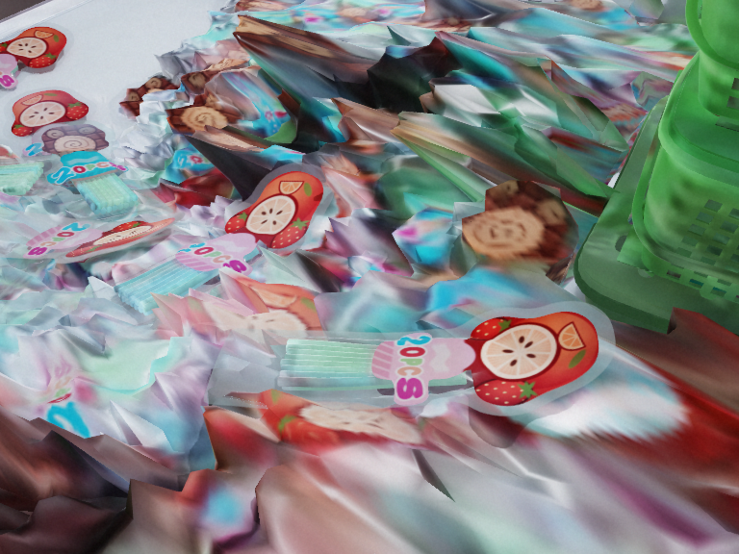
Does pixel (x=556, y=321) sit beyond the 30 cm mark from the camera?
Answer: yes
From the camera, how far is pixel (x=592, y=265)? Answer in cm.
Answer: 48.5
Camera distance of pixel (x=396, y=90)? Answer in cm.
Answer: 60.2
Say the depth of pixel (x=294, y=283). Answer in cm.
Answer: 50.9
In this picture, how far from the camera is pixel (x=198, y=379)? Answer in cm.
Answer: 43.0
